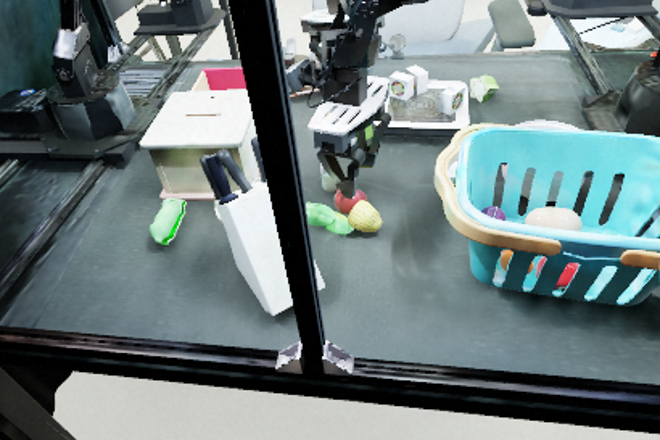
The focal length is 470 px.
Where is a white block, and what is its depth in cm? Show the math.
Pixel: (453, 92)
Opposite edges: (449, 114), (454, 84)
Size in the image = √((454 - 449)² + (114 - 84)²) = 30 px
Real size ≈ 5.0 cm
Depth = focal length × real size / size in the image = 470 × 5.0 / 30 = 78.3 cm
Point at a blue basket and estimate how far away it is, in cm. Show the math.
Pixel: (601, 279)
Opposite edges: (572, 299), (584, 130)
Size in the image = √((584 - 572)² + (299 - 130)²) = 169 px
Real size ≈ 19.4 cm
Depth = focal length × real size / size in the image = 470 × 19.4 / 169 = 54.0 cm
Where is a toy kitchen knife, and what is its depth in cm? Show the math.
Pixel: (242, 186)
Opposite edges: (219, 150), (248, 191)
Size in the image = √((248 - 219)² + (191 - 150)²) = 50 px
Real size ≈ 5.5 cm
Depth = focal length × real size / size in the image = 470 × 5.5 / 50 = 51.7 cm
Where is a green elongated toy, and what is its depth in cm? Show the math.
Pixel: (158, 229)
Opposite edges: (154, 240), (176, 199)
Size in the image = √((176 - 154)² + (240 - 199)²) = 47 px
Real size ≈ 6.9 cm
Depth = focal length × real size / size in the image = 470 × 6.9 / 47 = 69.0 cm
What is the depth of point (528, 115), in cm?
80.7
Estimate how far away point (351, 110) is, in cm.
52.9
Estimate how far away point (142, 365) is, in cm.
52.2
